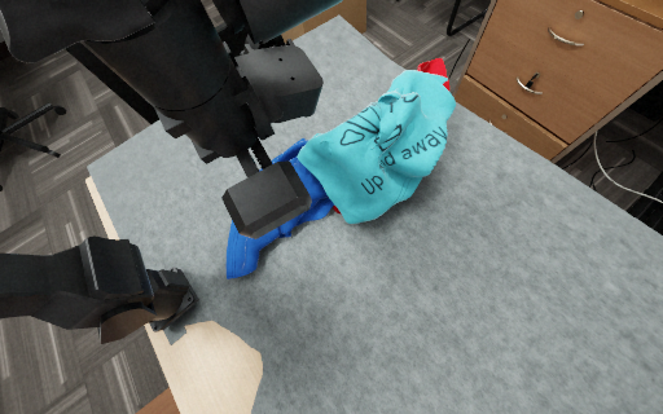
Measure the straight-line distance from the wooden furniture near <496, 60> to point <39, 347>.
Options: 2300 mm | 3707 mm | 5973 mm
-> 2300 mm
Find the depth of the turquoise shirt near <393, 137>.
Options: 333 mm | 535 mm
-> 333 mm
What is the depth value of the wooden furniture near <496, 60>?
Options: 1008 mm | 709 mm | 499 mm | 1431 mm
-> 1008 mm
Find the real distance, not the image one, between point <523, 48> and the turquoise shirt near <393, 137>.
Options: 950 mm | 1532 mm
-> 950 mm
What's the depth of point <39, 347> in this frame?
Options: 1153 mm | 1867 mm
-> 1153 mm
How much further from the camera does point <523, 48> appear to be than point <233, 237>?
Options: 1047 mm | 497 mm
-> 497 mm
For this image, determine the depth of point <86, 406>.
Options: 1040 mm | 538 mm
-> 1040 mm
